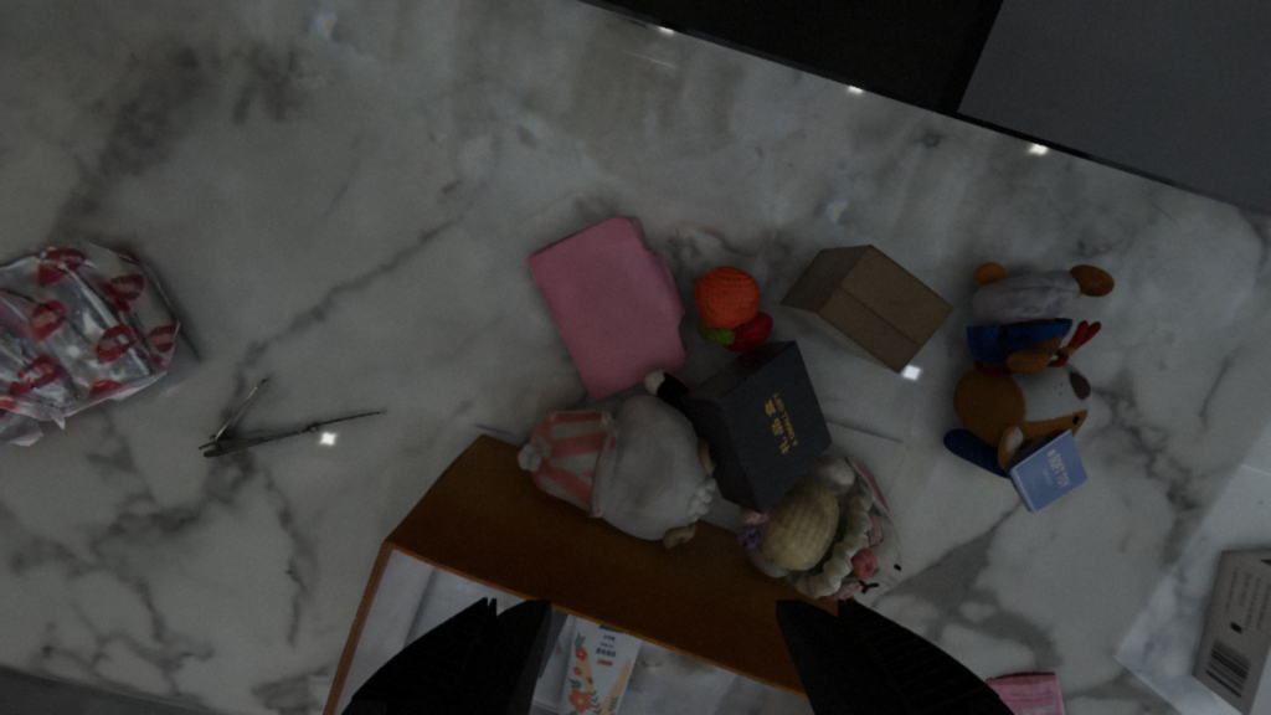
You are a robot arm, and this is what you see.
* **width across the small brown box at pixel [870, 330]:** 3.1 inches.
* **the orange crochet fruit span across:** 1.6 inches.
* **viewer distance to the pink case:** 9.4 inches.
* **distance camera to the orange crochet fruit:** 9.4 inches.
